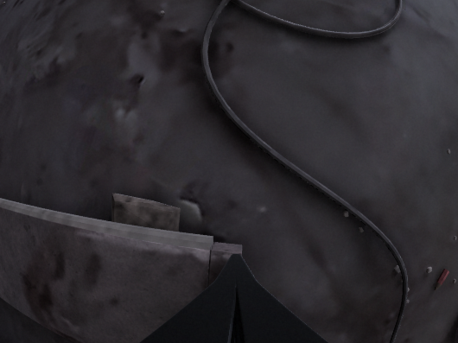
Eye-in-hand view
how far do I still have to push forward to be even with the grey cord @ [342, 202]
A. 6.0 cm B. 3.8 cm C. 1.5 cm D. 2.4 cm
B
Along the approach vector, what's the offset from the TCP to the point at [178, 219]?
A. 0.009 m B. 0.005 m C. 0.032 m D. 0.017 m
C
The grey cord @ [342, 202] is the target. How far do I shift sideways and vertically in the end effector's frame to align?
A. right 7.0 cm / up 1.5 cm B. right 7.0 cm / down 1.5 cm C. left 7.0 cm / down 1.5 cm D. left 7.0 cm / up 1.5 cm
A
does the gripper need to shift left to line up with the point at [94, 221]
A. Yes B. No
A
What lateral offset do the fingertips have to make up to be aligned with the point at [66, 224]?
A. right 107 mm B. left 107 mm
B
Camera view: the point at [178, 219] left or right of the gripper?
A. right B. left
B
